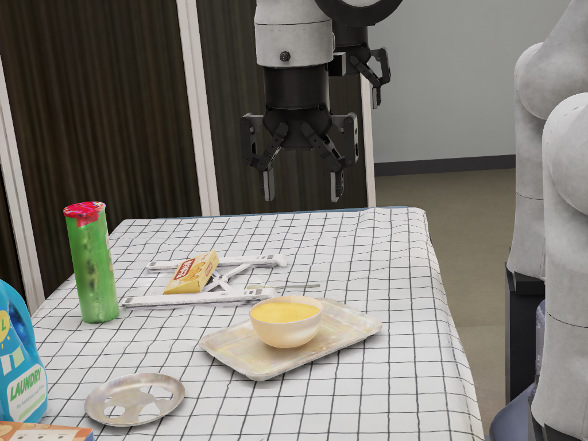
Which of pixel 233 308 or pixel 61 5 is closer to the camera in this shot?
pixel 233 308

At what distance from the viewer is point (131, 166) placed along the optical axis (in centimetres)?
211.6

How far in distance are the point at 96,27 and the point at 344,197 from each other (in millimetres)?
886

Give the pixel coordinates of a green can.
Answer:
(93,298)

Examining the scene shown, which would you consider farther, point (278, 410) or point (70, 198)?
point (70, 198)

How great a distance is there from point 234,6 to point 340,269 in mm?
882

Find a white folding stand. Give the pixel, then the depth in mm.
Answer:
(250, 262), 1681 mm

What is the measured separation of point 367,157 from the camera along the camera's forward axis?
2.51 m

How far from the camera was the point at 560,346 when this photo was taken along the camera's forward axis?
1.01 metres

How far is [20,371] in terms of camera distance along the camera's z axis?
1133 millimetres

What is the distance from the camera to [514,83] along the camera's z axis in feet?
4.86

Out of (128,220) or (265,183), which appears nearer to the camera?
(265,183)

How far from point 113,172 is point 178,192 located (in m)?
0.20

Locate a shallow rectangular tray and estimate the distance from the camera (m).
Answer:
[358, 325], 1.381 m

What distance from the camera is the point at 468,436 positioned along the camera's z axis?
106.8 cm

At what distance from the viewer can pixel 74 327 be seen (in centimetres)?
148.3

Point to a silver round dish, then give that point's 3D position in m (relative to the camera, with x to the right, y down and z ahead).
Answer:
[119,389], at (-0.253, 0.245, 1.249)

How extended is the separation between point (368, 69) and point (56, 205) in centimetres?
87.9

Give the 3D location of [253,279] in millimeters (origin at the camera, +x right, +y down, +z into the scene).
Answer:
(-77, 112, 1634)

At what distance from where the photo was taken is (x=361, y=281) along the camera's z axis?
1.57 metres

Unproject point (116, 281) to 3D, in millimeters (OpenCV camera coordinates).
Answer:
(-347, 119, 1683)

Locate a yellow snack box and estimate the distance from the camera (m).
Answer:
(194, 272), 1.577 m
